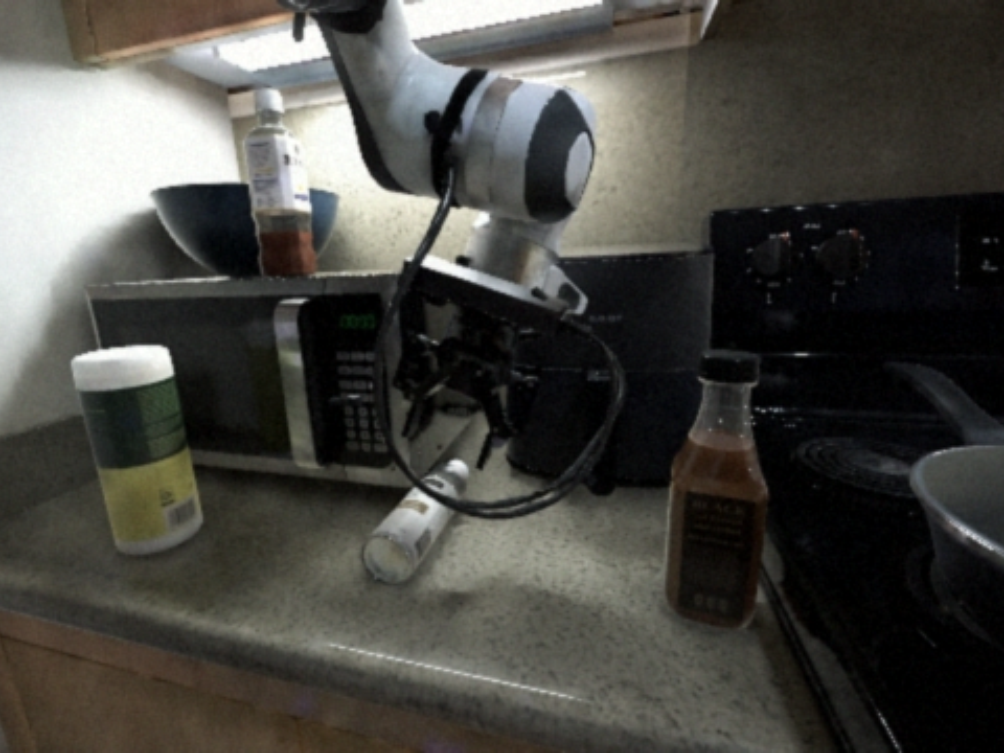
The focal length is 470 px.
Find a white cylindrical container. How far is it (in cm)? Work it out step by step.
Pixel: (385, 544)
Edges: (383, 522), (426, 553)
Size in pixels = sqrt((426 - 383)^2 + (553 - 522)^2) = 53 px
True size: about 5.2 cm
Distance = focal length * true size / size in pixels = 470 * 5.2 / 53 = 46.1 cm
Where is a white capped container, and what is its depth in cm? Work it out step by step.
Pixel: (134, 438)
Edges: (127, 389), (159, 551)
Size in pixels = sqrt((159 - 127)^2 + (551 - 389)^2) = 165 px
True size: about 17.9 cm
Distance = focal length * true size / size in pixels = 470 * 17.9 / 165 = 51.0 cm
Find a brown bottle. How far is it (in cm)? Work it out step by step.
Pixel: (720, 559)
Edges: (705, 625), (729, 385)
Size in pixels = sqrt((729 - 705)^2 + (625 - 385)^2) = 241 px
True size: about 19.3 cm
Distance = focal length * true size / size in pixels = 470 * 19.3 / 241 = 37.6 cm
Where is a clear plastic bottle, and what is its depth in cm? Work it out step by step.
Pixel: (289, 218)
Edges: (268, 109), (289, 276)
Size in pixels = sqrt((289 - 268)^2 + (276 - 109)^2) = 168 px
True size: about 19.5 cm
Distance = focal length * true size / size in pixels = 470 * 19.5 / 168 = 54.6 cm
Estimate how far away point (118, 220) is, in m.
0.73
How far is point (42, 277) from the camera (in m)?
0.63
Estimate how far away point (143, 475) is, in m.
0.48
